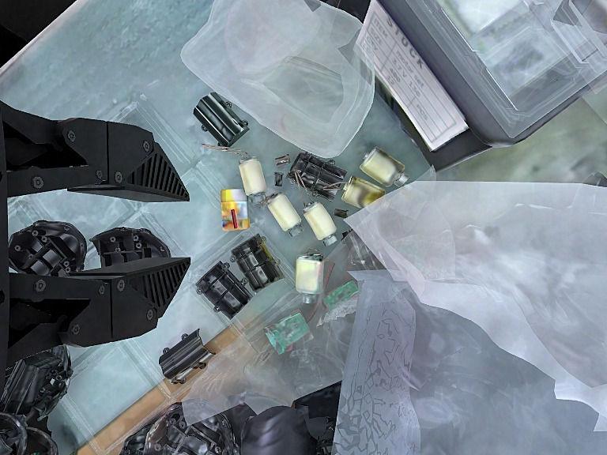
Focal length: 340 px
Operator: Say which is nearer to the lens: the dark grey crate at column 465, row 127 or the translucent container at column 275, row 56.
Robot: dark grey crate
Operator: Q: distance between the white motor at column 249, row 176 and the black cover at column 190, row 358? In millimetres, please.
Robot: 143
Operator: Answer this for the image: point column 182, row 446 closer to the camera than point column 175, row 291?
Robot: No.
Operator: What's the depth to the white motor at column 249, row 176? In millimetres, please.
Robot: 243
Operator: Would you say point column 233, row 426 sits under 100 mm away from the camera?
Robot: No.
